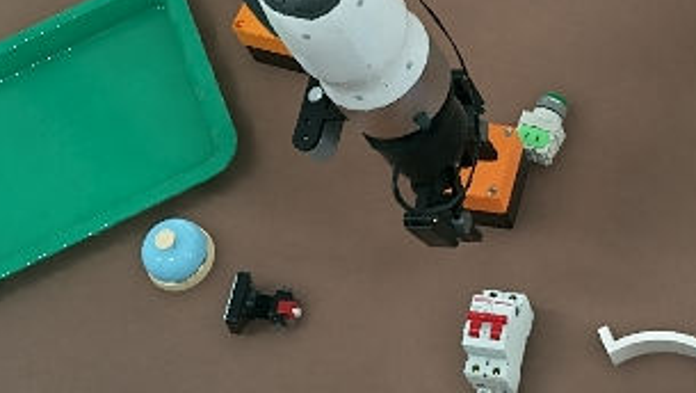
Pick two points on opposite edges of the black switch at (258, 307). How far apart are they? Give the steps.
Actual span ≈ 6.1 cm
Edges: (228, 299), (294, 318)
Apparent span = √((294 − 228)² + (318 − 299)²) = 69 px
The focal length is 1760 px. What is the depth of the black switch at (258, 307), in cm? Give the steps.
Distance = focal length × actual span / apparent span = 1760 × 6.1 / 69 = 155.6 cm
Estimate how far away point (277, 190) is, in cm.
166.3
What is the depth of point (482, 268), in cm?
156.9
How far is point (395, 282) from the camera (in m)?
1.58
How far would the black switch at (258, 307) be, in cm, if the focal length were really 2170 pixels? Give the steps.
Distance = focal length × actual span / apparent span = 2170 × 6.1 / 69 = 191.8 cm
